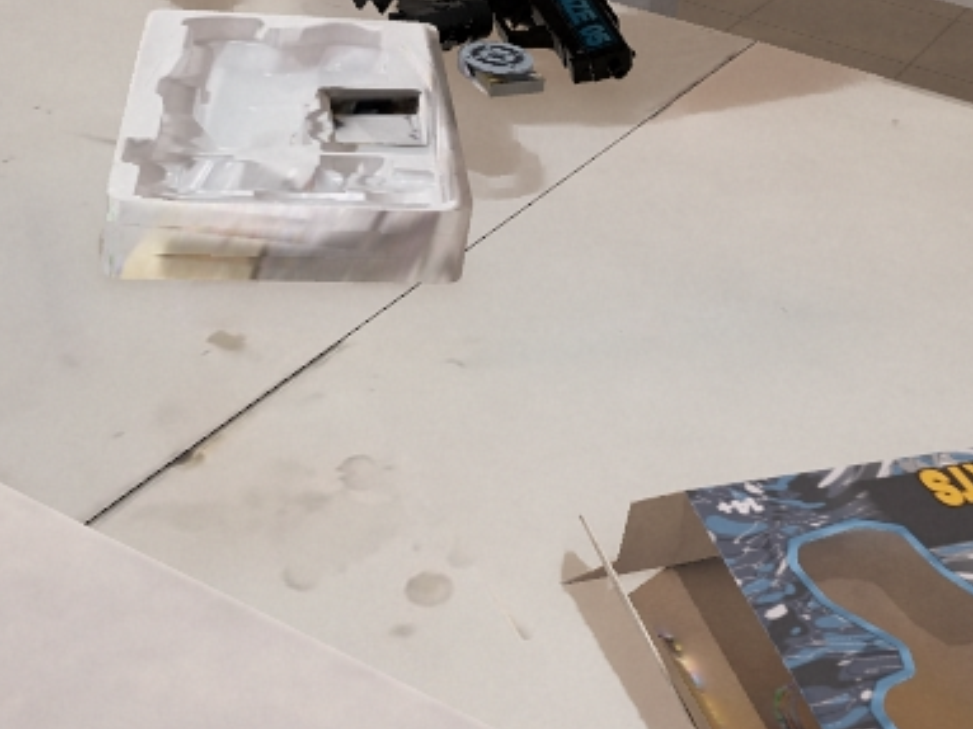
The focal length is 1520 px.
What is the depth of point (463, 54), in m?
0.894
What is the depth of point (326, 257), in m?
0.658
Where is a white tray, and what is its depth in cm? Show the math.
Position in the image: (199, 143)
Endpoints: (116, 143), (461, 150)
Size in the image = √((461 - 116)² + (150 - 143)²) = 345 px
Real size ≈ 15.5 cm
Depth = focal length × real size / size in the image = 1520 × 15.5 / 345 = 68.3 cm
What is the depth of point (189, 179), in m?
0.699
